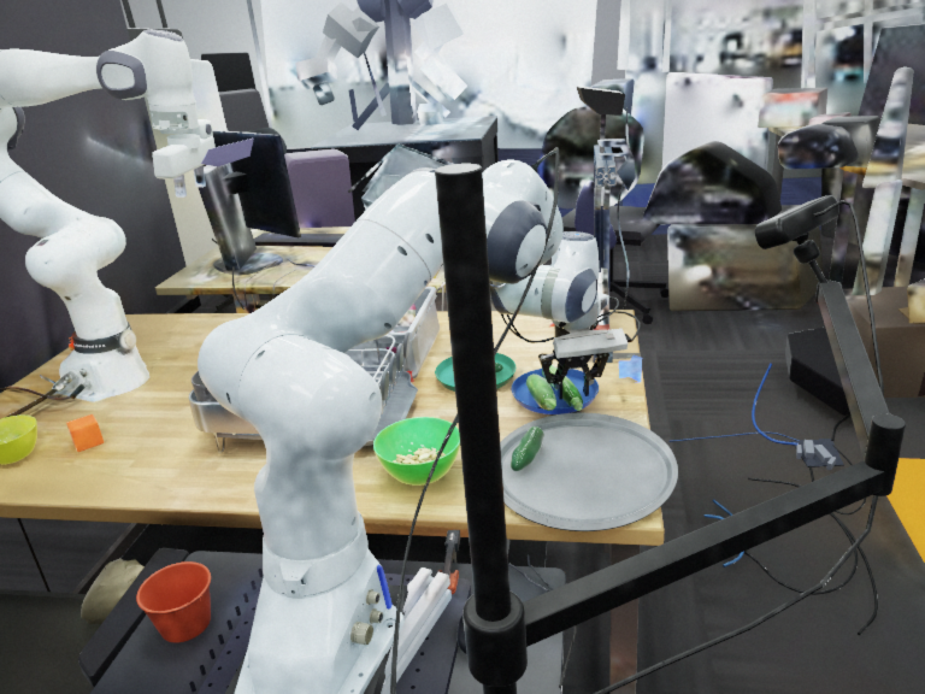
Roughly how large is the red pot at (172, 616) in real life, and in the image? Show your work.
Physical span: about 10.4 cm
Edge pixels: (173, 563), (173, 642)
Span in pixels = 642 - 563 = 79 px
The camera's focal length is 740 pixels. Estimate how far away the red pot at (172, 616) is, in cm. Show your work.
Distance from the camera = focal length * physical span / span in pixels = 740 * 10.4 / 79 = 97.4 cm
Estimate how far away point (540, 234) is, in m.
0.908
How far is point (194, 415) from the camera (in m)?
1.425
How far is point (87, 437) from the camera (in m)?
1.510
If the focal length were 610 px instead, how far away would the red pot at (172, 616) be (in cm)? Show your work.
Distance from the camera = focal length * physical span / span in pixels = 610 * 10.4 / 79 = 80.3 cm
